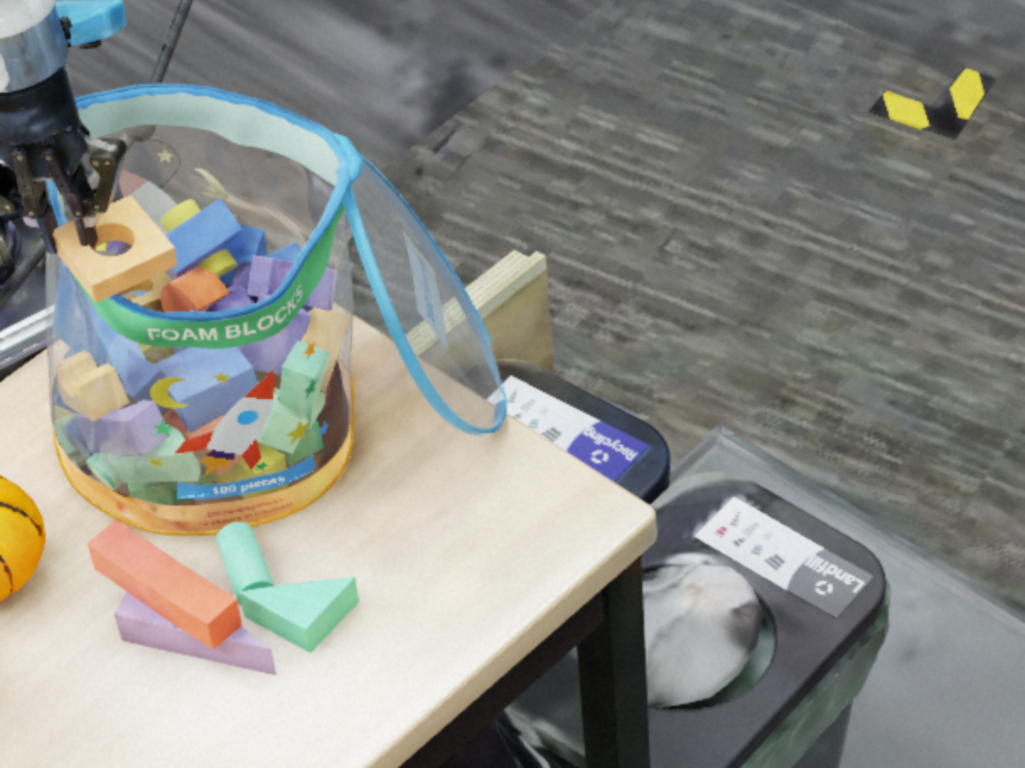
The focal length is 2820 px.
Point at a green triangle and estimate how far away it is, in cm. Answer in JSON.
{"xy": [300, 602], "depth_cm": 250.1}
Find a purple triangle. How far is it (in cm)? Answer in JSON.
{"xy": [135, 613], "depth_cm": 249.4}
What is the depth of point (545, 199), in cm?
428.0
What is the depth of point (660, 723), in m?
3.024
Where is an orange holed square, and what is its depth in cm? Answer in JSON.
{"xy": [93, 268], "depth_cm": 230.5}
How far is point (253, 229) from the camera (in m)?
2.677
